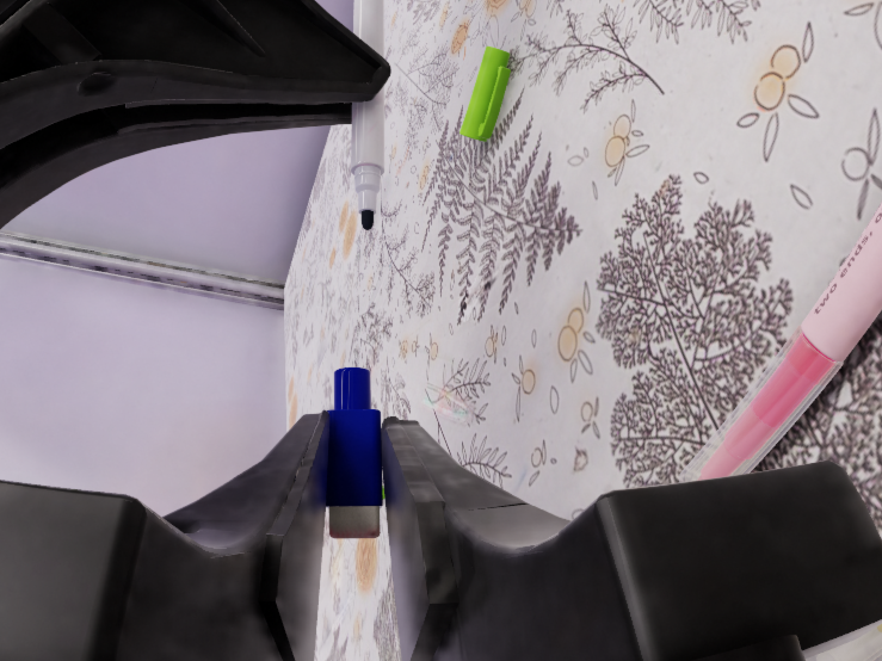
What's the camera's distance to the white pen at (364, 175)? Report lengths in centimetres. No need to be exact.
About 16 cm from the camera.
how far left-right is the green pen cap at (482, 125) relative to the hand
Report lengths in centimetres. No need to be exact.
Should be 6 cm to the right.
